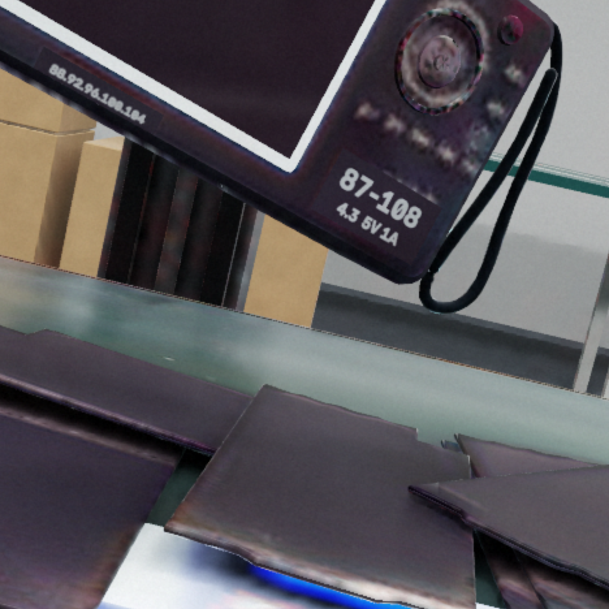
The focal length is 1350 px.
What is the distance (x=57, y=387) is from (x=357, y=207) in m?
0.093

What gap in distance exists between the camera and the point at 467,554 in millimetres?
298

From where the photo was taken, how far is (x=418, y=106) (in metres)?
0.321

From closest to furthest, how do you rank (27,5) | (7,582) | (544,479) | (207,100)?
(7,582), (27,5), (207,100), (544,479)

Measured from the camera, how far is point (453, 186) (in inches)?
13.13

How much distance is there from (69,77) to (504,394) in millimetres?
289

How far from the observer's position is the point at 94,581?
24.9 cm

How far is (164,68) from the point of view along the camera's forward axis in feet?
0.944

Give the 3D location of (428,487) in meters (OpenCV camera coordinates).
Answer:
(0.031, 0.045, 0.332)

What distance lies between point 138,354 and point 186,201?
18.97 inches

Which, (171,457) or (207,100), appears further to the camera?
(171,457)

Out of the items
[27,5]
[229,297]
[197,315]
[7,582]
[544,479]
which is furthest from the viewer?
[229,297]

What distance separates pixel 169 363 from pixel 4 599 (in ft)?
0.716

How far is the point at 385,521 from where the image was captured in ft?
1.002

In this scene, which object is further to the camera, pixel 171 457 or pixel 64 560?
pixel 171 457

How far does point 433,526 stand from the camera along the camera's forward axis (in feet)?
1.022

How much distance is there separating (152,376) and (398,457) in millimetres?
76

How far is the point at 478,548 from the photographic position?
0.330 meters

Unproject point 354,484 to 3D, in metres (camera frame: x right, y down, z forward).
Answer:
(0.012, 0.044, 0.326)

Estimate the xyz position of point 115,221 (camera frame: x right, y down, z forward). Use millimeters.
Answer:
(-133, -58, 943)

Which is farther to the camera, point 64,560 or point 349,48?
point 349,48

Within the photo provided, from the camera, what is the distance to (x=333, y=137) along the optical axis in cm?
31.3

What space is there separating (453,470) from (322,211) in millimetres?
89
